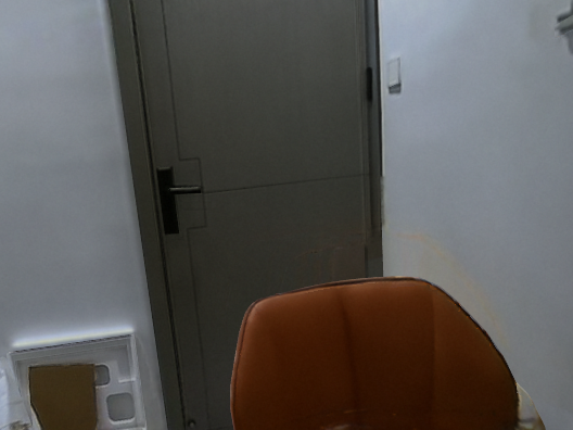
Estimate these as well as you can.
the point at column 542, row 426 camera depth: 74.6 centimeters
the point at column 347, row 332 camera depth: 84.1 centimeters
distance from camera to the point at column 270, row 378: 73.7 centimeters
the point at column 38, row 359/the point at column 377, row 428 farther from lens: The point at column 38, row 359
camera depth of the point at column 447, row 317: 84.1 centimeters
